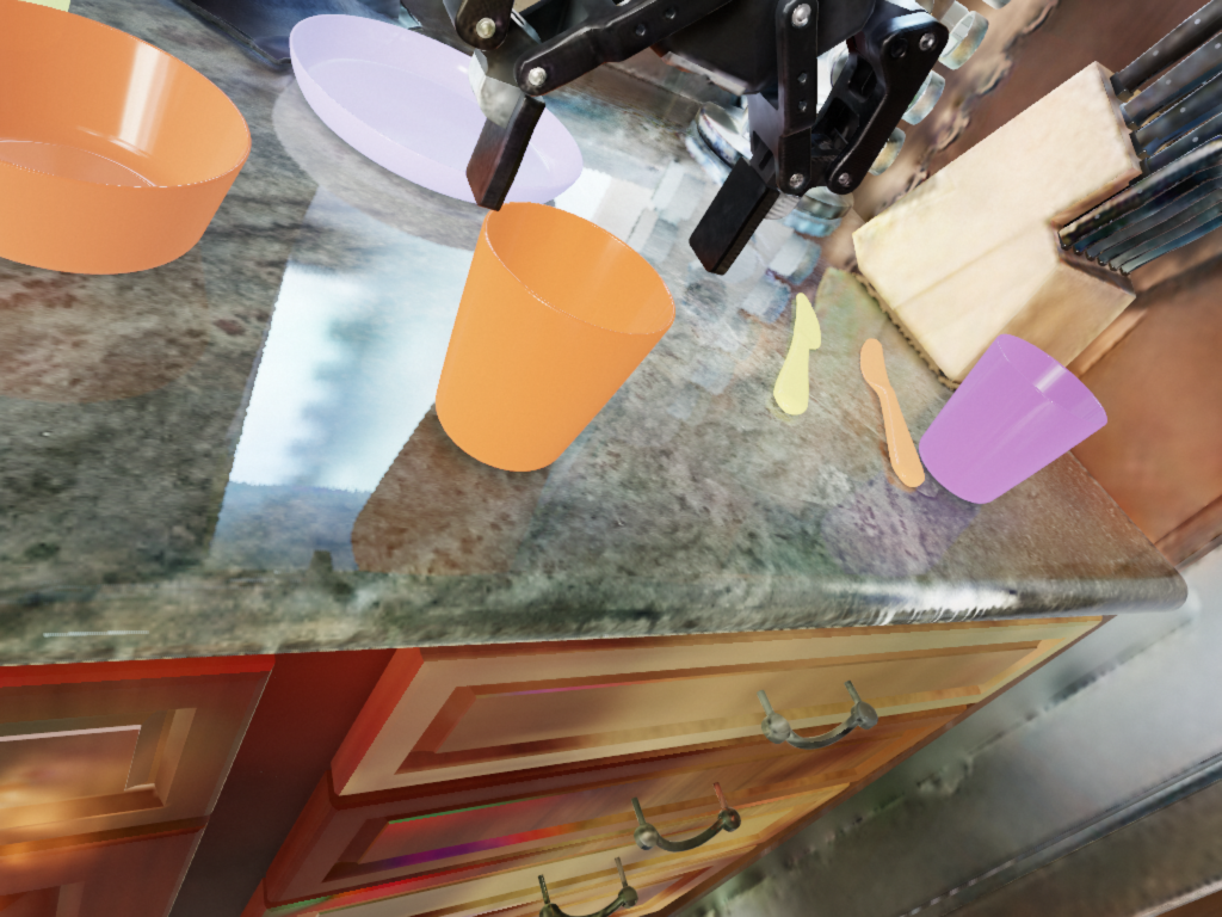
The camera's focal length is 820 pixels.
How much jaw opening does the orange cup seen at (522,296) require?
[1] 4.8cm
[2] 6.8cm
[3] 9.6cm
2
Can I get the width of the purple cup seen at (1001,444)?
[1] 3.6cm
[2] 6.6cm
2
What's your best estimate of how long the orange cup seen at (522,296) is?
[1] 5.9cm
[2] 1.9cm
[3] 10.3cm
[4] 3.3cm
3
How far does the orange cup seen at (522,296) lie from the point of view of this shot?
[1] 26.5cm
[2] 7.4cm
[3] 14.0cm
1
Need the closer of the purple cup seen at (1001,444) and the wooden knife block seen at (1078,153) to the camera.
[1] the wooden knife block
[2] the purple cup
2
